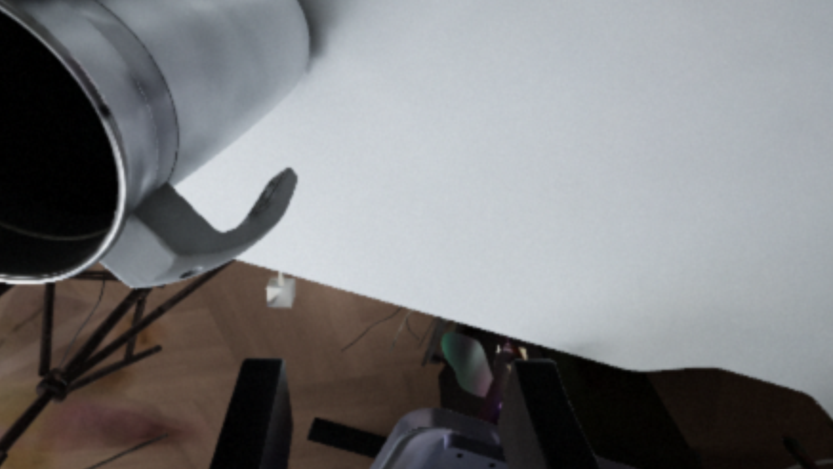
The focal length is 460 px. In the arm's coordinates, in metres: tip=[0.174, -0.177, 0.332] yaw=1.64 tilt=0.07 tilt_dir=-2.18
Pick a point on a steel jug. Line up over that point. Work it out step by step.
Steel jug: at (77, 88)
Where the gripper would land: (400, 90)
Offset right in the picture ≈ -0.152 m
Offset up in the picture ≈ 0.026 m
Picture right, in the arm's axes = (cos(yaw), sin(yaw)) = (cos(1.64), sin(1.64)) = (-0.069, 0.998)
Picture up, in the arm's axes = (-sin(yaw), cos(yaw)) = (-0.998, -0.069)
Move = offset right · picture right + offset up · picture up = -0.152 · (-0.069, 0.998) + 0.026 · (-0.998, -0.069) = (-0.015, -0.153) m
Target = tip + move = (0.174, -0.177) + (-0.015, -0.153) = (0.159, -0.330) m
Length of the move = √((-0.015)² + (-0.153)²) = 0.154 m
Lined up before the move (within 0.02 m)? 0.154 ≥ 0.02, so no
